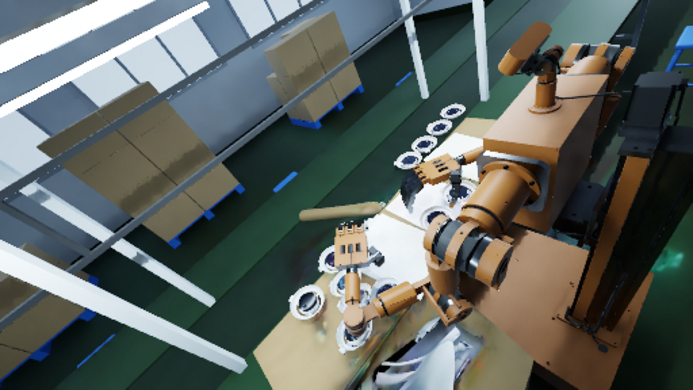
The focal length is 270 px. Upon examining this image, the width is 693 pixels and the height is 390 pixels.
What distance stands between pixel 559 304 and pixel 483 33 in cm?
138.8

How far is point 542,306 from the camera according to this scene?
1151 millimetres

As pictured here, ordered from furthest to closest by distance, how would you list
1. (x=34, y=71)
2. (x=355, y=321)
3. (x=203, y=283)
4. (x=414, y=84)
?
1. (x=414, y=84)
2. (x=203, y=283)
3. (x=34, y=71)
4. (x=355, y=321)

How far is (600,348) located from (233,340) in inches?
57.58

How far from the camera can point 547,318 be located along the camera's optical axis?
3.655 ft

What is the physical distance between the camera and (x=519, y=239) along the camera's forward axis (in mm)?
1394

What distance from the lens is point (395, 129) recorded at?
1.89 m

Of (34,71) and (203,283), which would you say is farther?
(203,283)

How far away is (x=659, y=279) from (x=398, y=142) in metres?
1.48

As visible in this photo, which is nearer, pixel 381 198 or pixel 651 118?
pixel 651 118

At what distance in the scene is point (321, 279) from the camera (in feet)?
4.00

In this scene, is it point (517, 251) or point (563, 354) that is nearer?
point (563, 354)

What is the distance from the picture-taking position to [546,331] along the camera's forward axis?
3.570 ft

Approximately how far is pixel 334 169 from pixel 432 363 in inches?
49.09

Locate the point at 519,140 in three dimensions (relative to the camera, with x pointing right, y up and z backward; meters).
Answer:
(0.397, 0.126, -0.614)

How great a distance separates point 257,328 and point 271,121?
0.90m

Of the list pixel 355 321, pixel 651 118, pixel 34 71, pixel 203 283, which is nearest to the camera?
pixel 651 118

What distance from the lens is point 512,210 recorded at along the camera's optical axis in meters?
0.58

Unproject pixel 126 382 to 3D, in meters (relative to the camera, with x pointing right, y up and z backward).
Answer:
(-1.031, -0.879, -1.252)

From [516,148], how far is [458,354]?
0.68 metres

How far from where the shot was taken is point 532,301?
46.39 inches

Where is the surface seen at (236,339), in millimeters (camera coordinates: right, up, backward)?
(-494, -645, -1195)

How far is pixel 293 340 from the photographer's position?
1.07 m
